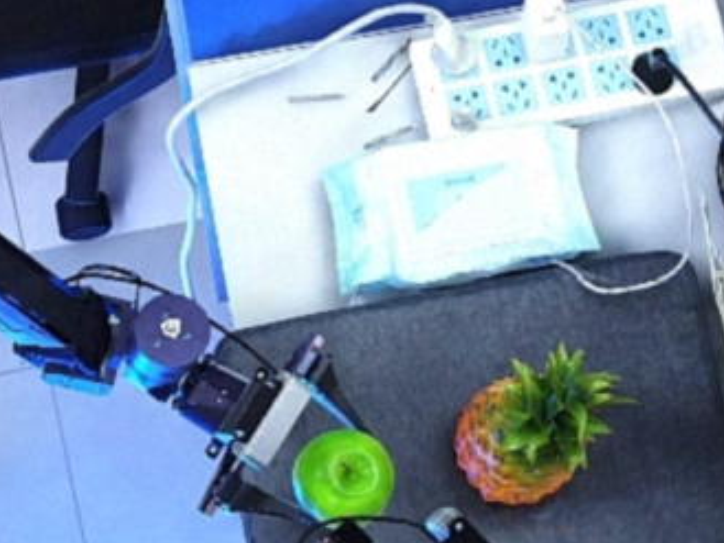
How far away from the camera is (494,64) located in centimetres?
368.2

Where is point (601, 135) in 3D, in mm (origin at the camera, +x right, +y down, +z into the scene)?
(205, -117, 3695)

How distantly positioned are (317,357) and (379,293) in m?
0.198

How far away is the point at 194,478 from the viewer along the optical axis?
4.375m

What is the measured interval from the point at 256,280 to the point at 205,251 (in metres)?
0.782

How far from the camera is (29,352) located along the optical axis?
343.8cm

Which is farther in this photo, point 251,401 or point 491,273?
point 491,273

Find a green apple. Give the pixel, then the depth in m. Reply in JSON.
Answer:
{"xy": [359, 478], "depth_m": 3.454}

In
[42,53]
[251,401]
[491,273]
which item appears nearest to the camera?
[251,401]

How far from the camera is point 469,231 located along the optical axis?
3617 millimetres

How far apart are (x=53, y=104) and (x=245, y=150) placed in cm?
82.7

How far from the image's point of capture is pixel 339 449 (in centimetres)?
345.1

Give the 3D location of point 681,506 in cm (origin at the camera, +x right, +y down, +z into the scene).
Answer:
(26.4, 19.5, 357.7)

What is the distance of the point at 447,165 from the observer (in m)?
3.633

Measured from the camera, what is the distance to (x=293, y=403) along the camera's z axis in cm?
338.6

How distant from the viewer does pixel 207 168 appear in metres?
3.692

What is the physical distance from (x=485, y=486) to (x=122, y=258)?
983 mm
